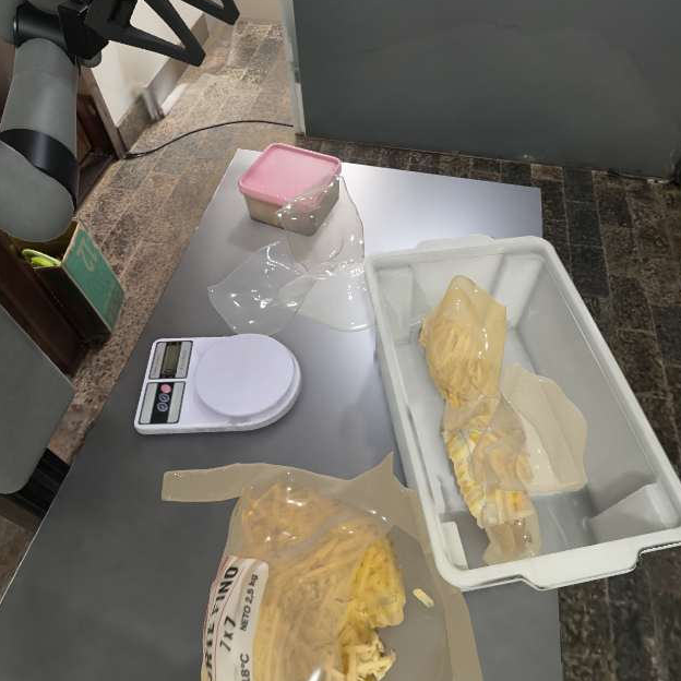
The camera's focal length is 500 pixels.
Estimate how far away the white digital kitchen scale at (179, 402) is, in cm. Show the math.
Actual size: about 22.6 cm
Edges: (143, 386), (301, 380)
Apparent size = sqrt((301 - 143)^2 + (386 - 380)^2) = 158 px
Depth = focal length * actual size / apparent size = 500 * 22.6 / 158 = 71.5 cm
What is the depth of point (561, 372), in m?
0.70
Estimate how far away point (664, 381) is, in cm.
182.1
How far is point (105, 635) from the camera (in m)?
0.56
